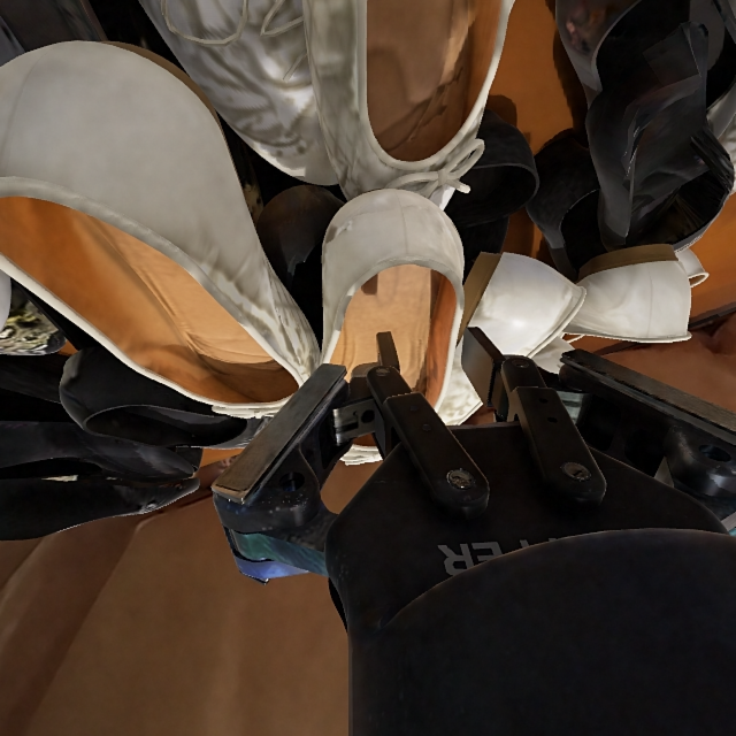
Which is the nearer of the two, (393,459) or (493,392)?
(393,459)

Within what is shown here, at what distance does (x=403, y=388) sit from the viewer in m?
0.114

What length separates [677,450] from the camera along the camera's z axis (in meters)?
0.088

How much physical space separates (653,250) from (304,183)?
0.246 metres

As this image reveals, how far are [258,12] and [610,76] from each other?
0.711 feet

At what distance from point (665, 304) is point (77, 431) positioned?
19.02 inches

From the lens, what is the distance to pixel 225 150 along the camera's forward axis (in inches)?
4.25

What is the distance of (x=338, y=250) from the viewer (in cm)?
14.0

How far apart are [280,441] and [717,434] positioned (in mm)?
110

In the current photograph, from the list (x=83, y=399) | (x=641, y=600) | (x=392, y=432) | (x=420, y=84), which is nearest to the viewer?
(x=641, y=600)

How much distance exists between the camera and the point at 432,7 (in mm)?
145

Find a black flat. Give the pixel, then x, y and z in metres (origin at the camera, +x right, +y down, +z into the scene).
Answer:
(48,505), at (-0.256, 0.110, 0.282)

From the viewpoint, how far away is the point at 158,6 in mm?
121

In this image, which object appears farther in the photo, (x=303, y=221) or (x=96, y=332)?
(x=303, y=221)

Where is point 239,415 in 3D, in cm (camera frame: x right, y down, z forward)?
(-8.9, 3.3, 24.3)

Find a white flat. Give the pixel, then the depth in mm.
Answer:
(642, 307), 247 mm

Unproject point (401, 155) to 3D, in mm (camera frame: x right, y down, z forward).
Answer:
(18, -114, 188)

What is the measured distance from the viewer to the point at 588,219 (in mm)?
342

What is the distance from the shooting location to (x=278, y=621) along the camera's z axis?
48.8 cm

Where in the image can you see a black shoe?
(660,99)
